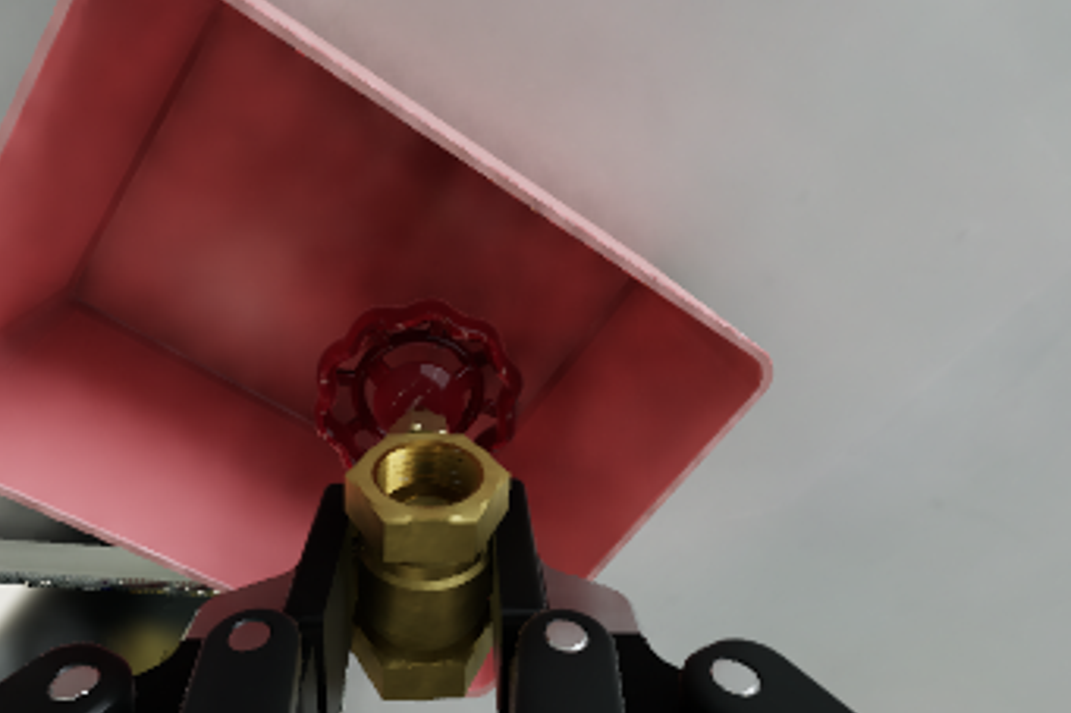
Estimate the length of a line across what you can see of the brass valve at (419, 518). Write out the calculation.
Physical size ≈ 7.7 cm
Edges: (419, 298), (419, 699)
Size in the image = 699 - 298 = 401 px
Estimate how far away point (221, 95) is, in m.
0.173
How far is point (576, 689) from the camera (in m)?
0.078
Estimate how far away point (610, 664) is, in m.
0.082
